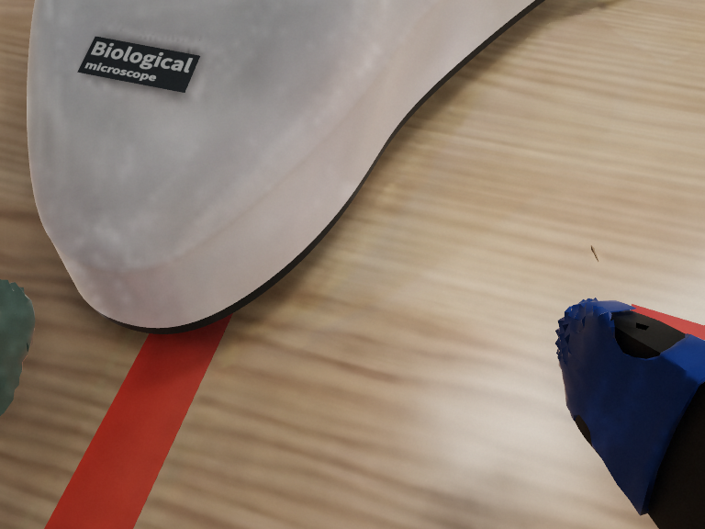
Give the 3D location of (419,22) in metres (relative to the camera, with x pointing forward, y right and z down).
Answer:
(0.155, 0.016, -0.058)

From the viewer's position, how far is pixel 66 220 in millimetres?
132

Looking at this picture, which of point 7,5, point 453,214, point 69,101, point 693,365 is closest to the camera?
point 693,365

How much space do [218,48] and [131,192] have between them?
0.035m

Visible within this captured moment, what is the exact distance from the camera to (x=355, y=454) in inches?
5.72

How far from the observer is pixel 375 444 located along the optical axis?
0.146m

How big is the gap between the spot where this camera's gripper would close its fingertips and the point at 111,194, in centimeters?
4.3

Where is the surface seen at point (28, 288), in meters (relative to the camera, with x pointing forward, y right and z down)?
(0.174, -0.087, 0.007)

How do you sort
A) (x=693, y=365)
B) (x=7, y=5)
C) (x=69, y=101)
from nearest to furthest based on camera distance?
(x=693, y=365), (x=69, y=101), (x=7, y=5)

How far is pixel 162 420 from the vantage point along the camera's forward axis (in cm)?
15.1

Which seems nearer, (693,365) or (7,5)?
(693,365)

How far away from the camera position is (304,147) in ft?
0.450

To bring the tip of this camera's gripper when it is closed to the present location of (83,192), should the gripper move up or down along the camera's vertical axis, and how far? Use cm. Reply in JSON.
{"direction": "up", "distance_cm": 2.1}

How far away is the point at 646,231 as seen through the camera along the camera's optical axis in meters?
0.176

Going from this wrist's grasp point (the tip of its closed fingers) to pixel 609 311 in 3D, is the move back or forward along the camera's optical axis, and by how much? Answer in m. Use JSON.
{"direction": "back", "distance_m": 0.020}

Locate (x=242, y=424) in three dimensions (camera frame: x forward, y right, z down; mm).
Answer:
(150, -26, 37)

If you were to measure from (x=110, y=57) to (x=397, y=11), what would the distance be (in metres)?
0.063

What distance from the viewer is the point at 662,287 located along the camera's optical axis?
0.546 feet

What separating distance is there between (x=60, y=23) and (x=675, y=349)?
13.5 centimetres

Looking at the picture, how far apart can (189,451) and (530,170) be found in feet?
0.401

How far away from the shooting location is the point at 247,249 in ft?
0.469

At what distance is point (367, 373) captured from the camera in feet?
0.512

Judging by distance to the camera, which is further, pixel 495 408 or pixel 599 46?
pixel 599 46

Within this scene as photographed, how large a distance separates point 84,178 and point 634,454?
0.373ft

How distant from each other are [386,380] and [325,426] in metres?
0.018

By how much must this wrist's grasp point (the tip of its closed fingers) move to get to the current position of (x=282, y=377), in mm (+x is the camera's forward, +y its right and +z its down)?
(35, -5, 21)
